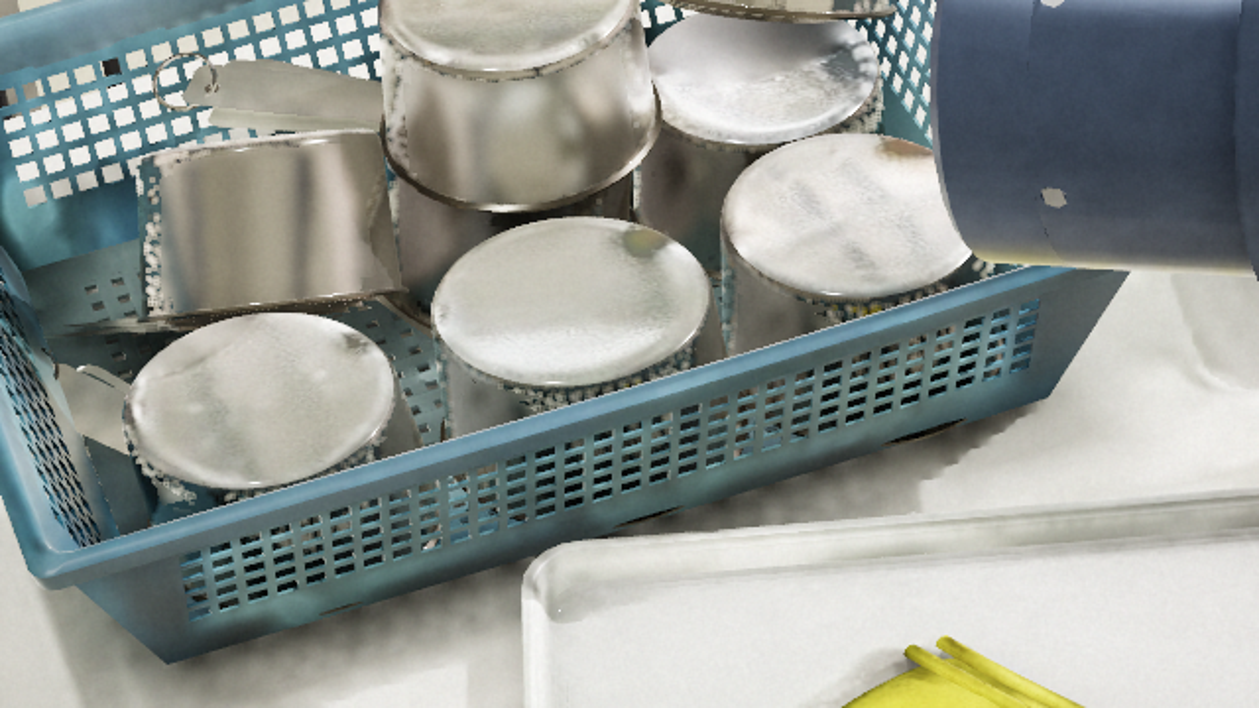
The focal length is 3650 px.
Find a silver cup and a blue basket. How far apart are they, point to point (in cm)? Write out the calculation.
Silver cup: pixel (581, 107), depth ≈ 108.9 cm
Blue basket: pixel (50, 44), depth ≈ 116.0 cm
Gap in the image plane ≈ 17.1 cm
Depth gap = 116.0 - 108.9 = 7.1 cm
Distance = √(gap in the image plane² + depth gap²) = √(17.1² + 7.1²) = 18.5 cm
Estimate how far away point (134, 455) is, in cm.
104.1
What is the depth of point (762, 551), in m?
1.052
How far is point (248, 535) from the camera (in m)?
1.003
